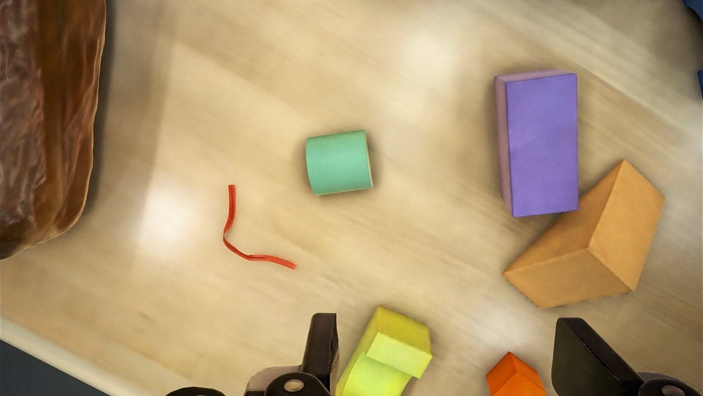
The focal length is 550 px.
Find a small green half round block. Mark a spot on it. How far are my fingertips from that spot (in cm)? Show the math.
Where the fingertips would meet: pixel (440, 336), depth ~ 16.5 cm
Small green half round block: pixel (342, 172), depth ~ 32.6 cm
Ahead = object depth - fingertip depth = 32.6 - 16.5 = 16.1 cm
Right of the fingertips ~ -3.2 cm
Down from the fingertips ~ -5.6 cm
Distance = sqrt(ahead**2 + right**2 + down**2) = sqrt(16.1**2 + (-3.2)**2 + (-5.6)**2) = 17.3 cm
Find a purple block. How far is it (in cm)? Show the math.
Location: (534, 190)
Opposite edges: (534, 70), (542, 214)
Size in the image = sqrt((542 - 534)**2 + (214 - 70)**2) = 144 px
Physical size ~ 7.9 cm
Distance from the camera = focal length * physical size / size in the image = 550 * 7.9 / 144 = 30.2 cm
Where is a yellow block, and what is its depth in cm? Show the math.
Location: (389, 370)
Opposite edges: (356, 347), (412, 376)
Size in the image = sqrt((412 - 356)**2 + (376 - 347)**2) = 63 px
Physical size ~ 4.1 cm
Distance from the camera = focal length * physical size / size in the image = 550 * 4.1 / 63 = 35.8 cm
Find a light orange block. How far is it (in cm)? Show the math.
Location: (620, 223)
Opposite edges: (540, 308), (660, 193)
Size in the image = sqrt((660 - 540)**2 + (308 - 193)**2) = 166 px
Physical size ~ 10.1 cm
Distance from the camera = focal length * physical size / size in the image = 550 * 10.1 / 166 = 33.5 cm
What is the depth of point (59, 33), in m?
0.266
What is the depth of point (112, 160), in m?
0.353
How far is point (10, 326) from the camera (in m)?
0.393
